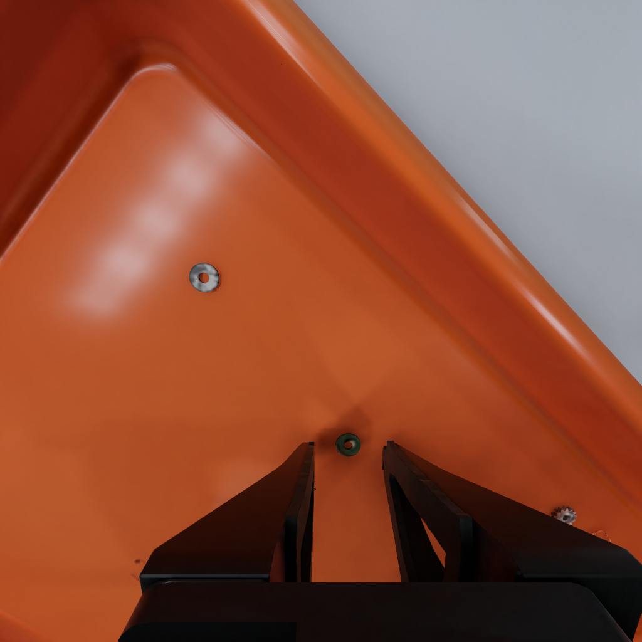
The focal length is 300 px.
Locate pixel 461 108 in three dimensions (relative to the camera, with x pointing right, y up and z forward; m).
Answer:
(0.051, 0.077, 0.111)

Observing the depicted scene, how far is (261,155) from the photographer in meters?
0.110

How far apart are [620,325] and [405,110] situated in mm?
128

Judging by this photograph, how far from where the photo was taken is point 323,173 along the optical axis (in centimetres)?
9.8

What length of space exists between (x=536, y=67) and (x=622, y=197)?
6.0 cm

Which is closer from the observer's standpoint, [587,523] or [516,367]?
[516,367]

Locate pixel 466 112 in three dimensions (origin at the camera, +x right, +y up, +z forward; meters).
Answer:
(0.053, 0.076, 0.111)

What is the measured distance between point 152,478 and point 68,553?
0.063m

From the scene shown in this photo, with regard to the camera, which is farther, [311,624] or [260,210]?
[260,210]

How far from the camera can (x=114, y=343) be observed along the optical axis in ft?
0.412

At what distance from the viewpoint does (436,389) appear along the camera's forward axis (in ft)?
0.437

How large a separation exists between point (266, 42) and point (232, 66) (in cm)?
2.3

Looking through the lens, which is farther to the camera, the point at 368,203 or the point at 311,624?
the point at 368,203

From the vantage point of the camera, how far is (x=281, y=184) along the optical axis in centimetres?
11.3

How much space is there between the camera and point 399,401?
0.134 metres

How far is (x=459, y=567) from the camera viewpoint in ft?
0.203

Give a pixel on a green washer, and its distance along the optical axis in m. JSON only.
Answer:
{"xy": [355, 442], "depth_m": 0.137}

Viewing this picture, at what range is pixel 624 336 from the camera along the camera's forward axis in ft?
0.434
